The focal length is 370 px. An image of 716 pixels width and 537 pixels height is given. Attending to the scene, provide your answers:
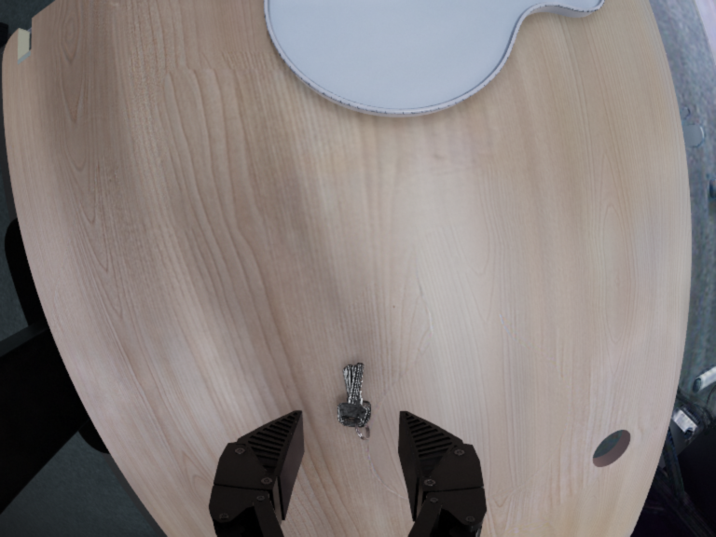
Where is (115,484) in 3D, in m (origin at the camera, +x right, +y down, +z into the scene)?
(-0.957, 0.850, 1.074)

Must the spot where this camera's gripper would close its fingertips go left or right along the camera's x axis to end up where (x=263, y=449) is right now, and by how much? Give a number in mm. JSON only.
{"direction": "left", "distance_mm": 39}

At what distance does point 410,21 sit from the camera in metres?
0.200

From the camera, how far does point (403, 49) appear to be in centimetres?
20.5

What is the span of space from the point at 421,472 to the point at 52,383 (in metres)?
0.504

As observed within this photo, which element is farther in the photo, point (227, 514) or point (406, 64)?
point (406, 64)

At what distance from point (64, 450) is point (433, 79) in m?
1.718

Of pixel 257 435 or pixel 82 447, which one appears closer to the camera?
pixel 257 435

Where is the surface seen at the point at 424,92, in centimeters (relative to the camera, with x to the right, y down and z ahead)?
(4.1, -10.9, 21.1)

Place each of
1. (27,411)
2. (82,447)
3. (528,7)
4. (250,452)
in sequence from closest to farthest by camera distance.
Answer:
(250,452), (528,7), (27,411), (82,447)

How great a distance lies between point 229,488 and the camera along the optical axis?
0.118m

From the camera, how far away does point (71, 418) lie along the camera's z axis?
15.07 inches

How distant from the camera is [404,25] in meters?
0.201

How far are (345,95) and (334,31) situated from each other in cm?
4.5

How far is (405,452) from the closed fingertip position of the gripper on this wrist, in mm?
40

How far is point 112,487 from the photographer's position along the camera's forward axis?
1079mm

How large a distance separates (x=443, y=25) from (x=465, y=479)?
0.251 metres

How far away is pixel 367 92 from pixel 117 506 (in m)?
1.757

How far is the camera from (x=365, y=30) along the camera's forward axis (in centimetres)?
20.2

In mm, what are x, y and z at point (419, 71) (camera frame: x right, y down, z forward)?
(39, -123, 208)

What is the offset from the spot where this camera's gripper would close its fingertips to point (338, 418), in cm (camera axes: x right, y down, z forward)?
(-1.1, 2.1, 6.8)

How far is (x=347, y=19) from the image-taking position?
0.200 metres

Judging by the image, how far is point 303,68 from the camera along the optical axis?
0.681 ft

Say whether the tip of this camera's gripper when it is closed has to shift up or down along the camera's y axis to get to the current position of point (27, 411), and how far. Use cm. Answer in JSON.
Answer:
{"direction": "down", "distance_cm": 8.7}

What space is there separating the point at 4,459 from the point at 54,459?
4.418ft

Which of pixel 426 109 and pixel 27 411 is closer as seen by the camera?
pixel 426 109

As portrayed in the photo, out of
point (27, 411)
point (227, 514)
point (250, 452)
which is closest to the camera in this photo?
point (227, 514)
